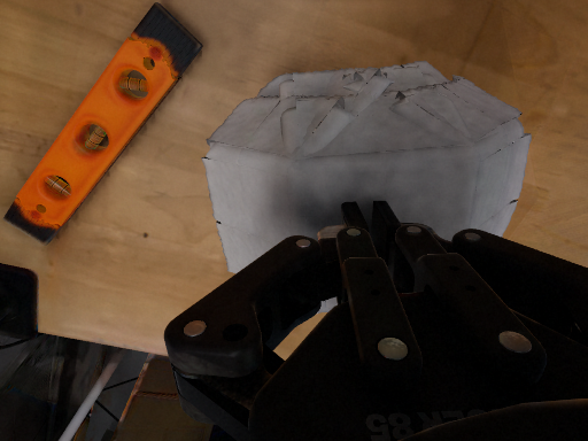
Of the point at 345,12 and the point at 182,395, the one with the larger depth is the point at 345,12.
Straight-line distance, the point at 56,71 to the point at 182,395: 29.5 centimetres.
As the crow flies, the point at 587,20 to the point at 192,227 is 36.8 centimetres.
